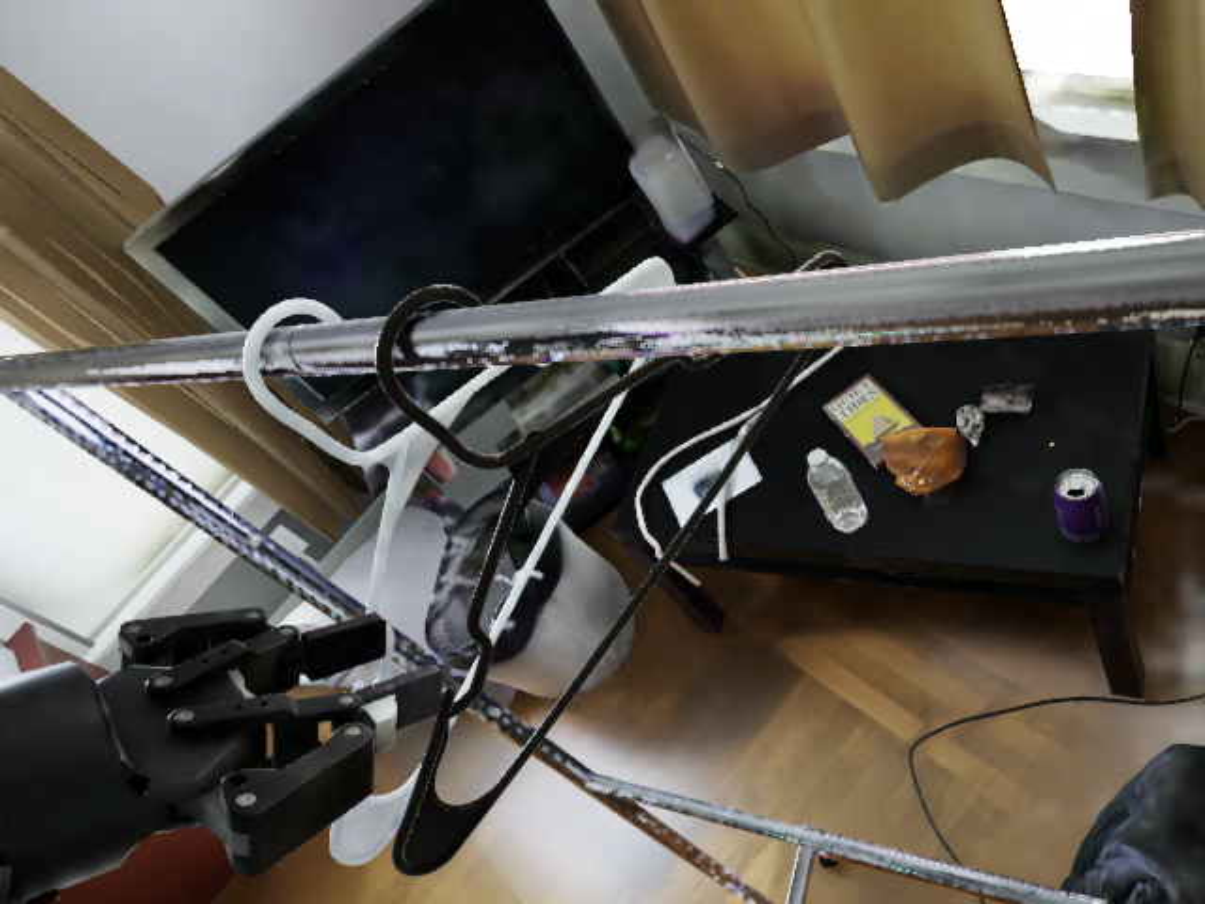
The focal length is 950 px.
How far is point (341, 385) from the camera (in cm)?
227.0
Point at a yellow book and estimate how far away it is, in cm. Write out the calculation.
Location: (880, 415)
Edges: (851, 438), (892, 397)
Apparent size = √((892 − 851)² + (438 − 397)²) = 58 px
Physical size ≈ 10.8 cm
Distance = focal length × physical size / apparent size = 950 × 10.8 / 58 = 176.9 cm
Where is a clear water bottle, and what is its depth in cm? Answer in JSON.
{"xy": [825, 488], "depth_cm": 152.9}
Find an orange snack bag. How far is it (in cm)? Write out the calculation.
Location: (912, 460)
Edges: (888, 467), (957, 453)
Apparent size = √((957 − 888)² + (467 − 453)²) = 70 px
Physical size ≈ 11.2 cm
Distance = focal length × physical size / apparent size = 950 × 11.2 / 70 = 152.0 cm
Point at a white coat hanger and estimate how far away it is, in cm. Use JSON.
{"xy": [409, 458], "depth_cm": 50.6}
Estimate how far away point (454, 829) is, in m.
0.500
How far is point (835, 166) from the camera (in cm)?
216.1
